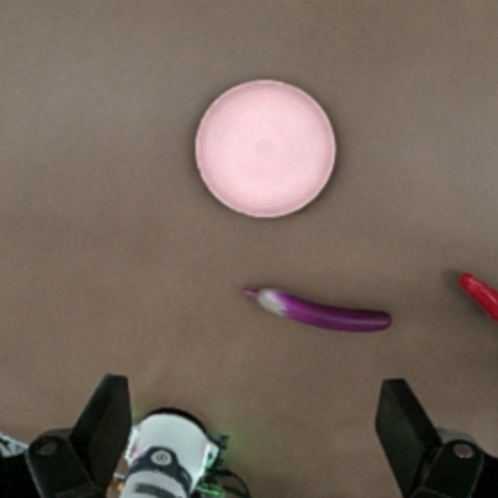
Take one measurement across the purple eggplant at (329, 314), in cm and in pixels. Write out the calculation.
True span ≈ 22.0 cm
Edges: (256, 299), (387, 327)
Span in pixels = √((387 - 256)² + (327 - 299)²) = 134 px
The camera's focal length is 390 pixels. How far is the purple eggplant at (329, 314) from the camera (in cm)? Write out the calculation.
Depth = focal length · true span / span in pixels = 390 · 22.0 / 134 = 64.0 cm
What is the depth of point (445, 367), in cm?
67.4
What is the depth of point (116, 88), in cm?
53.2
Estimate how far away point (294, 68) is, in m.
0.510
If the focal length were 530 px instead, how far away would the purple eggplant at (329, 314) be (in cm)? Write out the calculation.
Depth = focal length · true span / span in pixels = 530 · 22.0 / 134 = 87.0 cm
